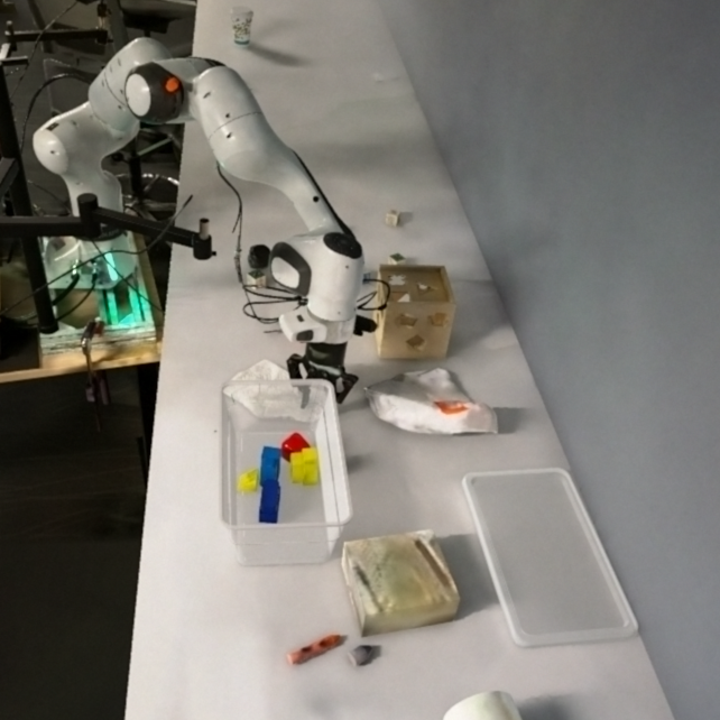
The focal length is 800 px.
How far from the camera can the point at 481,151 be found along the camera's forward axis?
2.03 meters

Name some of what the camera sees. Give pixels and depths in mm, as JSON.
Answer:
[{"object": "cup", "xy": [241, 20], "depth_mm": 2893}, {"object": "small carton", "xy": [407, 570], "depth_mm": 1207}, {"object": "white crumpled bag", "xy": [418, 391], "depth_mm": 1605}, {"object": "wooden shape sorter box", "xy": [424, 315], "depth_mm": 1620}, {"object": "translucent tub lid", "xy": [551, 606], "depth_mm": 1251}]

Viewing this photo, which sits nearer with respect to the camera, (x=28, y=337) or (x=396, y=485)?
(x=396, y=485)

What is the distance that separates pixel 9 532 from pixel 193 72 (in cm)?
172.0

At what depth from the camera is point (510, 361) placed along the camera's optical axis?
171.3 cm

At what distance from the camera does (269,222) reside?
2.06 metres

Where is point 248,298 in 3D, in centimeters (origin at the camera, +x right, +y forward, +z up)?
(-24.3, 174.4, 13.3)

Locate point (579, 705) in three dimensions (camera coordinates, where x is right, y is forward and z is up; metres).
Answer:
(0.312, 1.134, -0.493)

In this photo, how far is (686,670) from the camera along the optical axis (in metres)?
1.10

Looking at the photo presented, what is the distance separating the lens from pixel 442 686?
44.70 inches

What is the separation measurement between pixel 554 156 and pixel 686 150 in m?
0.47

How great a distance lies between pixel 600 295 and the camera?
136.9cm

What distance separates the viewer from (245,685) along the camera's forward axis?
1.11m

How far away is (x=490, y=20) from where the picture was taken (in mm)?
1958

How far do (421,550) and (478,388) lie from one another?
0.48m

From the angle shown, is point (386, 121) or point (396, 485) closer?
point (396, 485)

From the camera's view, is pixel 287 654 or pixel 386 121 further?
pixel 386 121

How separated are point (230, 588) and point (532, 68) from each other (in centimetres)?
119.6
